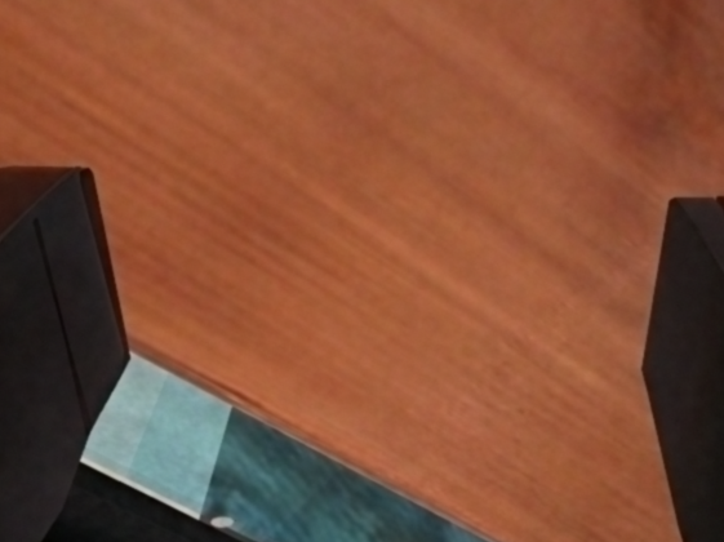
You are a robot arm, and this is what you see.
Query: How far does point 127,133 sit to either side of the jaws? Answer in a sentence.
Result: It's 49 millimetres left.
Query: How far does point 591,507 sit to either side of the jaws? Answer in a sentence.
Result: It's 45 millimetres right.
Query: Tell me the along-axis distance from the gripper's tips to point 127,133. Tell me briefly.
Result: Point 127,133: 71 millimetres.
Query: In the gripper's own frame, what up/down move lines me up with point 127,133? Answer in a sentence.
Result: Move 15 millimetres down.
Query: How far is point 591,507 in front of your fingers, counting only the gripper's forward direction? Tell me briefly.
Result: Roughly 71 millimetres.
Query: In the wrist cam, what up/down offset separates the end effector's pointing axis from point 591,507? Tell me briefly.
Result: Roughly 114 millimetres down.
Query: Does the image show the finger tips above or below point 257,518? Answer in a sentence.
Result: The finger tips appear above point 257,518 in the image.
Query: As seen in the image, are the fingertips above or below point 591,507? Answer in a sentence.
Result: In the image, the fingertips are above point 591,507.
